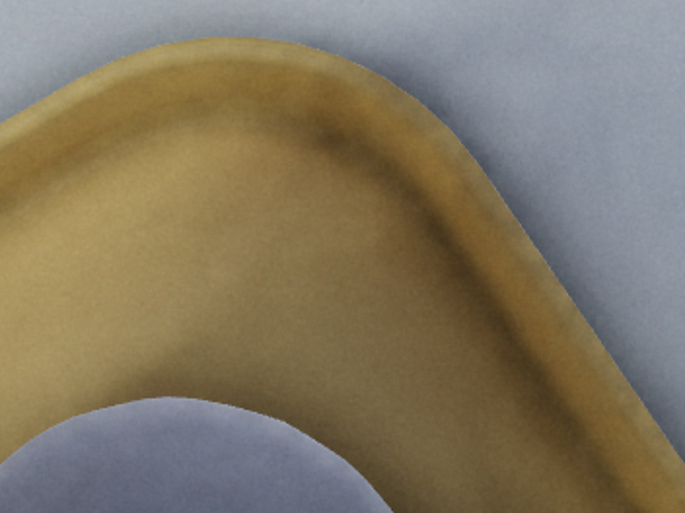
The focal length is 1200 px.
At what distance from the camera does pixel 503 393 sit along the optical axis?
0.500ft

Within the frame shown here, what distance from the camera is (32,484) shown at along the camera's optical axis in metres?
0.113

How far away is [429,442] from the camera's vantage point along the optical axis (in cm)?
15.1

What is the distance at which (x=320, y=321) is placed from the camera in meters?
0.153

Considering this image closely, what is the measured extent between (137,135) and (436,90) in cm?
4.1

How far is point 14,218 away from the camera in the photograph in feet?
0.500

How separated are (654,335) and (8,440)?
8.3 cm

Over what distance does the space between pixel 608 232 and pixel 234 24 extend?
0.057 m

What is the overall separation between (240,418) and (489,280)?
0.047 meters

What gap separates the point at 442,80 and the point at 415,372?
40mm

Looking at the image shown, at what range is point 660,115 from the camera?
0.164m

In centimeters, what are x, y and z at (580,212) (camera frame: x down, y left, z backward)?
(-0.6, -3.1, -16.1)

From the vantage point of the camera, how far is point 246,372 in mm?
151

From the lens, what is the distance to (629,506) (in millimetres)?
150

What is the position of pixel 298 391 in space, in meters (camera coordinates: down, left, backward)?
(0.017, 0.006, -0.151)

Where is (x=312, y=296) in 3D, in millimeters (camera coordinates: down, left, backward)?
(5, 4, -153)

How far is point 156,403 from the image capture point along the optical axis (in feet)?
0.380
